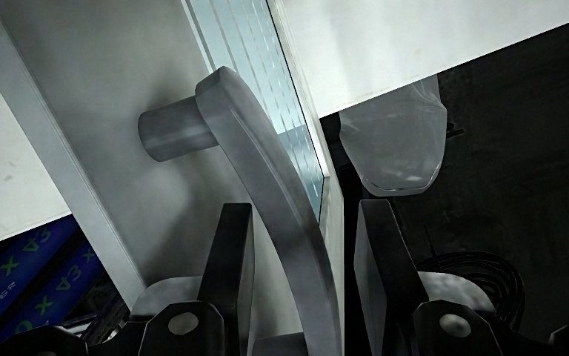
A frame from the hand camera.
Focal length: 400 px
(1) Find the distance between the surface at x=464, y=193 and the camera.
Solution: It's 143.0 centimetres away.
(2) Which object, the surface at x=293, y=288 or the surface at x=94, y=158, has more distance to the camera?
Solution: My answer is the surface at x=293, y=288.
(3) Tell which is farther away: the surface at x=478, y=114 or the surface at x=276, y=321.
Solution: the surface at x=478, y=114
(4) Tell me the distance between the surface at x=94, y=158 and the surface at x=293, y=288.
Solution: ~5.8 centimetres
(5) Quick one: depth of the surface at x=333, y=138?
Solution: The camera is 141.5 centimetres from the surface at x=333, y=138.
